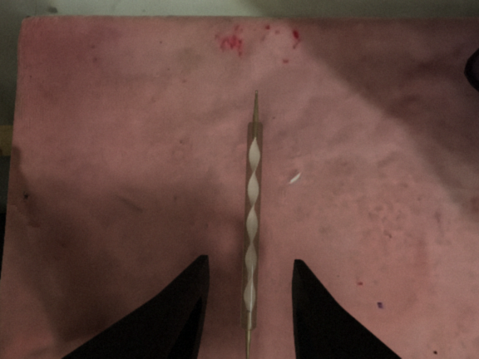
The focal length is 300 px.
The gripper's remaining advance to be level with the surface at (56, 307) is 1.1 cm.
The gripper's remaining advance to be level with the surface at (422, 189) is 4.3 cm.
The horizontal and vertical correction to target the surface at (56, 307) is 9.5 cm left and 3.8 cm down.
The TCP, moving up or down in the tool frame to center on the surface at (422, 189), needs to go 1.3 cm up.
